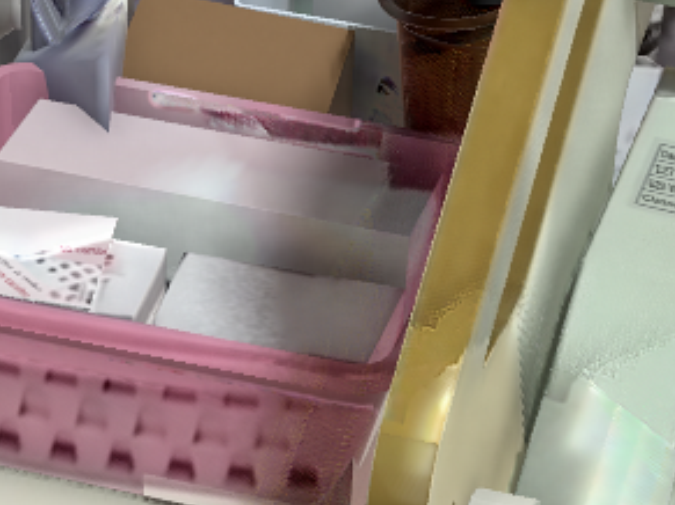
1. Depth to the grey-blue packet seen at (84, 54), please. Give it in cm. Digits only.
111
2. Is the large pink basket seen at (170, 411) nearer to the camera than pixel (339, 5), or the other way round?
large pink basket seen at (170, 411)
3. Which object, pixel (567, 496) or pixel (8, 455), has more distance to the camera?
pixel (8, 455)
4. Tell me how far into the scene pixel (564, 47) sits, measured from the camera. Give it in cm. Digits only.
75
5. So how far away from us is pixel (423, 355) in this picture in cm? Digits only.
70
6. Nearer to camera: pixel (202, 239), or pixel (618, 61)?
pixel (618, 61)
